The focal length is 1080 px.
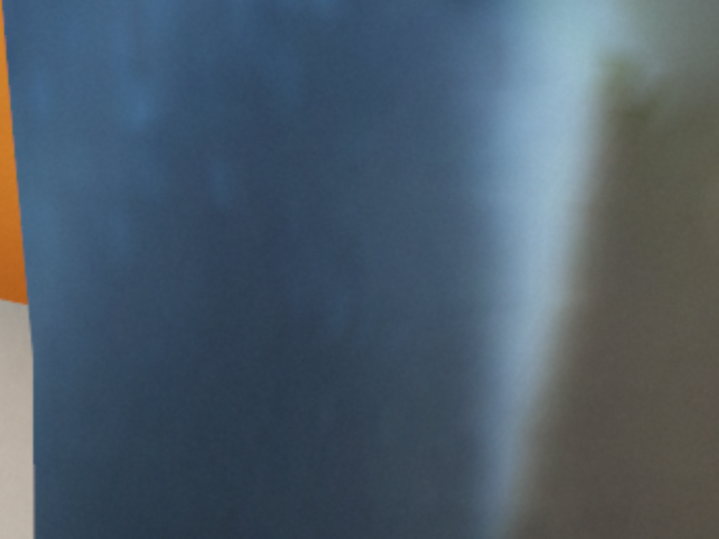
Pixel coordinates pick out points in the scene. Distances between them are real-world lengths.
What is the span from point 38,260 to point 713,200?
0.124 ft

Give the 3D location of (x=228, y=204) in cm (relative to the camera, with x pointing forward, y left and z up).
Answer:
(6.0, 0.7, 0.4)

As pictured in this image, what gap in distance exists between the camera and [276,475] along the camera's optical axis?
0.063m

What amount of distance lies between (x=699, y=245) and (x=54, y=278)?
36 mm

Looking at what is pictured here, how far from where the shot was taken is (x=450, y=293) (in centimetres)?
6.0

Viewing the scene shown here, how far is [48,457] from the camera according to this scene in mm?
64

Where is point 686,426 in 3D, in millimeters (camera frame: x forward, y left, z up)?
(61, -19, -9)

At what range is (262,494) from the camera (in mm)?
63

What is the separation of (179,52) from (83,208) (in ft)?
0.033

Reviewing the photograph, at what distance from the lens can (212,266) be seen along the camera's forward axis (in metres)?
0.061

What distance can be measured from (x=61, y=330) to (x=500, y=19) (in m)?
0.030

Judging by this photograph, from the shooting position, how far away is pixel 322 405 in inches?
2.44

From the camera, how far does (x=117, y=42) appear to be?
60 millimetres

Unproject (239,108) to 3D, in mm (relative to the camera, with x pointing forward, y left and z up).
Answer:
(60, 7, 9)

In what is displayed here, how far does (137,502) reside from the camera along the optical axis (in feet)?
0.210

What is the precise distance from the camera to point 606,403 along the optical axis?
6.1 cm
